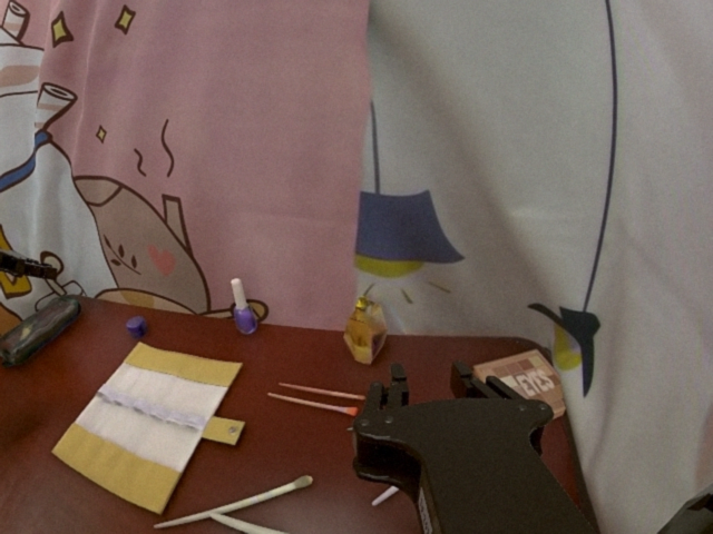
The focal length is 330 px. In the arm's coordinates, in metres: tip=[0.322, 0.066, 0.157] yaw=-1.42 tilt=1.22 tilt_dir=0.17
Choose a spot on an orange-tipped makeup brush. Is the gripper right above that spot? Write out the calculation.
Orange-tipped makeup brush: pixel (354, 409)
Going straight down, the gripper lands at: (408, 476)
Gap right in the picture ≈ -0.050 m
Gap up in the picture ≈ 0.085 m
Picture right, in the arm's axes = (cos(yaw), sin(yaw)) = (cos(-1.42), sin(-1.42)) = (0.150, -0.989)
Picture up, in the arm's axes = (-sin(yaw), cos(yaw)) = (0.989, 0.150)
Move = gap right · picture right + gap up · picture up = -0.050 · (0.150, -0.989) + 0.085 · (0.989, 0.150) = (0.077, 0.062) m
New position = tip + move = (0.322, 0.066) + (0.077, 0.062) = (0.399, 0.128) m
Distance to move = √(0.077² + 0.062²) = 0.099 m
Lined up (within 0.02 m)? 0.099 ≥ 0.02, so no
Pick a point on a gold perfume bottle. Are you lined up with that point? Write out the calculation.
Gold perfume bottle: pixel (373, 332)
Going straight down, the gripper lands at: (408, 476)
Gap right in the picture ≈ -0.026 m
Gap up in the picture ≈ 0.167 m
Picture right, in the arm's axes = (cos(yaw), sin(yaw)) = (cos(-1.42), sin(-1.42)) = (0.150, -0.989)
Picture up, in the arm's axes = (-sin(yaw), cos(yaw)) = (0.989, 0.150)
Move = gap right · picture right + gap up · picture up = -0.026 · (0.150, -0.989) + 0.167 · (0.989, 0.150) = (0.161, 0.051) m
New position = tip + move = (0.322, 0.066) + (0.161, 0.051) = (0.483, 0.117) m
Distance to move = √(0.161² + 0.051²) = 0.169 m
Lined up (within 0.02 m)? 0.169 ≥ 0.02, so no
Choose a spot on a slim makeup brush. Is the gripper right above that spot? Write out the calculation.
Slim makeup brush: pixel (284, 488)
Going straight down, the gripper lands at: (408, 476)
Gap right in the picture ≈ -0.111 m
Gap up in the picture ≈ -0.014 m
Picture right, in the arm's axes = (cos(yaw), sin(yaw)) = (cos(-1.42), sin(-1.42)) = (0.150, -0.989)
Picture up, in the arm's axes = (-sin(yaw), cos(yaw)) = (0.989, 0.150)
Move = gap right · picture right + gap up · picture up = -0.111 · (0.150, -0.989) + (-0.014) · (0.989, 0.150) = (-0.030, 0.108) m
New position = tip + move = (0.322, 0.066) + (-0.030, 0.108) = (0.292, 0.174) m
Distance to move = √((-0.030)² + 0.108²) = 0.112 m
Lined up (within 0.02 m)? 0.112 ≥ 0.02, so no
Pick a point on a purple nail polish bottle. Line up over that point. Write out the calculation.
Purple nail polish bottle: pixel (242, 316)
Going straight down, the gripper lands at: (408, 476)
Gap right in the picture ≈ -0.211 m
Gap up in the picture ≈ 0.224 m
Picture right, in the arm's axes = (cos(yaw), sin(yaw)) = (cos(-1.42), sin(-1.42)) = (0.150, -0.989)
Picture up, in the arm's axes = (-sin(yaw), cos(yaw)) = (0.989, 0.150)
Move = gap right · picture right + gap up · picture up = -0.211 · (0.150, -0.989) + 0.224 · (0.989, 0.150) = (0.190, 0.242) m
New position = tip + move = (0.322, 0.066) + (0.190, 0.242) = (0.512, 0.308) m
Distance to move = √(0.190² + 0.242²) = 0.308 m
Lined up to begin with (within 0.02 m)? 0.308 ≥ 0.02, so no
